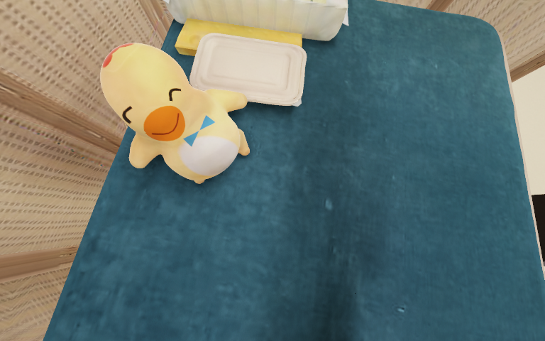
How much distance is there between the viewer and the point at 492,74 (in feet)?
1.212

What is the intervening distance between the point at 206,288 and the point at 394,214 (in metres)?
0.309

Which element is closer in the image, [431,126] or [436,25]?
[431,126]

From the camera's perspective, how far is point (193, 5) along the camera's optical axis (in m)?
0.328

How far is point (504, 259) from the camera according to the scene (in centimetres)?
28.3

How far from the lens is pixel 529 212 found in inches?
11.93

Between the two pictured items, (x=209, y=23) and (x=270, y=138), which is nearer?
(x=270, y=138)

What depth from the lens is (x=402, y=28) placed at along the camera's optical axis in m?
0.389

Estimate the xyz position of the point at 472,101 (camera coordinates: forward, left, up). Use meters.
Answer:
(0.352, -0.392, 0.135)

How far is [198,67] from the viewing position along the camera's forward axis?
0.303 meters

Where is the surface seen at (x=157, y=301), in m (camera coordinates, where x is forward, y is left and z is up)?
(0.248, 0.158, -0.181)

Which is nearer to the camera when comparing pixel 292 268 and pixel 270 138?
pixel 292 268

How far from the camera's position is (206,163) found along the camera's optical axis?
220mm

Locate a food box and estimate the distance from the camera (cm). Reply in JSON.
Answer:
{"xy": [230, 57], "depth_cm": 31.5}

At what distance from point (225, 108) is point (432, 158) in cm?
36.1

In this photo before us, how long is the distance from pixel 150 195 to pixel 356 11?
1.810 ft

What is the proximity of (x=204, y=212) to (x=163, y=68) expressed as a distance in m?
0.194

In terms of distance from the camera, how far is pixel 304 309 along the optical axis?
0.254 metres
